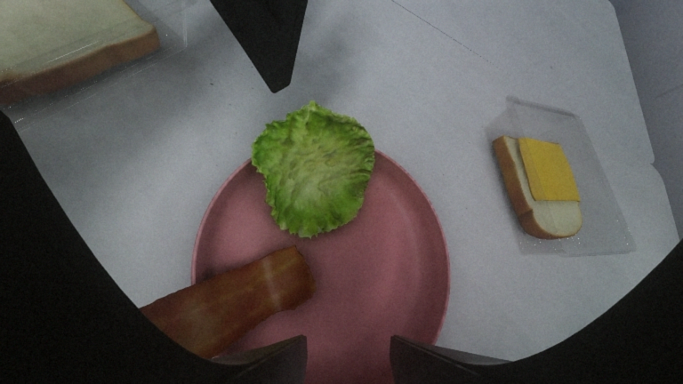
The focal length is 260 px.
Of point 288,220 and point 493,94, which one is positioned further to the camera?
point 493,94

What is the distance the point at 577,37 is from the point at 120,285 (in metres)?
0.90

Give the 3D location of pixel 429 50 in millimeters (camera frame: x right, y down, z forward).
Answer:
(132, -211, 387)

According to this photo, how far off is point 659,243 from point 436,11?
1.721ft

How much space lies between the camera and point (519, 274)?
30.2cm

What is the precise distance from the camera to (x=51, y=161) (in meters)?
0.19

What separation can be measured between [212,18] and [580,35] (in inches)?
30.86

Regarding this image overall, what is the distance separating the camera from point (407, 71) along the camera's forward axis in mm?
354

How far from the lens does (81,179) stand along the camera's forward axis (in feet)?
0.63

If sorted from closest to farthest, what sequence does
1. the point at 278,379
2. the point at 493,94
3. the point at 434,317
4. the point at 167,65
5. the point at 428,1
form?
the point at 278,379, the point at 434,317, the point at 167,65, the point at 493,94, the point at 428,1

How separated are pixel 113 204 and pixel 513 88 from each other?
21.34 inches

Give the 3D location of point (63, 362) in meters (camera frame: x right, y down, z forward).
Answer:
(-0.019, 0.011, 0.017)

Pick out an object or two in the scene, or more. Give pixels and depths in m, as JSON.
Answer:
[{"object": "brown bacon strip", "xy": [206, 331], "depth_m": 0.152}, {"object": "green lettuce leaf", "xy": [308, 198], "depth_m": 0.232}]

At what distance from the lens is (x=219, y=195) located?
186 mm

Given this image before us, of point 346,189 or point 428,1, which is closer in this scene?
point 346,189

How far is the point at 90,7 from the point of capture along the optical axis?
21.0 centimetres

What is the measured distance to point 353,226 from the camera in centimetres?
24.7

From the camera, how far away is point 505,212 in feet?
1.07
